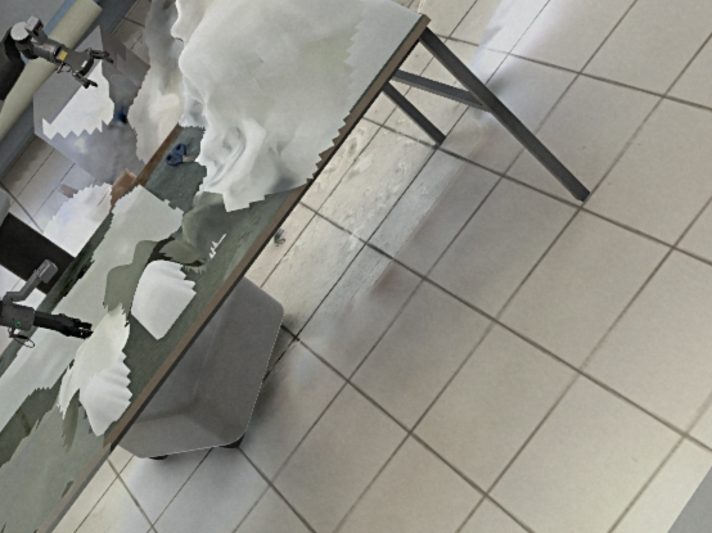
depth of the point at <297, 240> relative to the point at <505, 347>, how much more
A rough figure will do.
Answer: 0.9 m
how far away is the point at <528, 414> from the camera in this shot
A rough figure will do.
Answer: 2.8 m
How far is the grey-green jagged sheet located at <34, 497> from where the picture was taken? A rough figure will do.
Answer: 2.7 m
